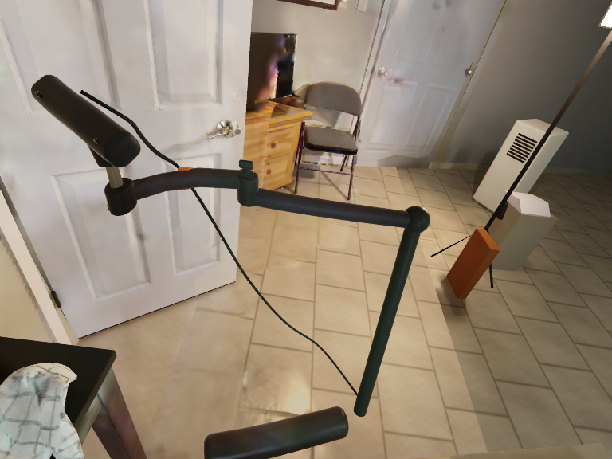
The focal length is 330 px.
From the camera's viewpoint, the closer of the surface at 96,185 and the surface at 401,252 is the surface at 401,252.
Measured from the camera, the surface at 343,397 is 143 cm away.
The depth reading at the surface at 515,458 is 77 cm.
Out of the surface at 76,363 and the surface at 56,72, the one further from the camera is the surface at 56,72.
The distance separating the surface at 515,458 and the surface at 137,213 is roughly 135 cm.
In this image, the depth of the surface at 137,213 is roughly 123 cm.
